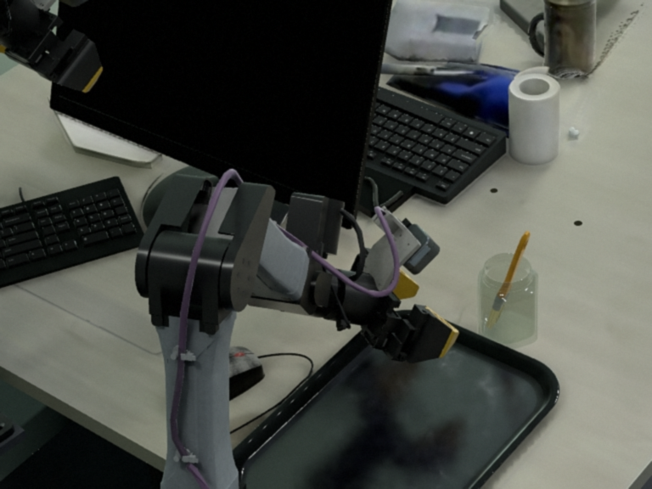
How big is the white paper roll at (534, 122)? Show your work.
Actual size ≈ 13.1 cm
Edge pixels: (534, 67), (534, 165)
Size in pixels = 165 − 67 = 98 px
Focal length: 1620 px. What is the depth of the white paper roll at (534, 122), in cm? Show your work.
Distance = focal length × actual size / size in pixels = 1620 × 13.1 / 98 = 216.6 cm
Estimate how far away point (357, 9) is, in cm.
184.7
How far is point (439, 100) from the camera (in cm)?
225.3
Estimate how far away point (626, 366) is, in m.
1.830
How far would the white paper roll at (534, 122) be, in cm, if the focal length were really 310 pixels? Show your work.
Distance = focal length × actual size / size in pixels = 310 × 13.1 / 98 = 41.4 cm
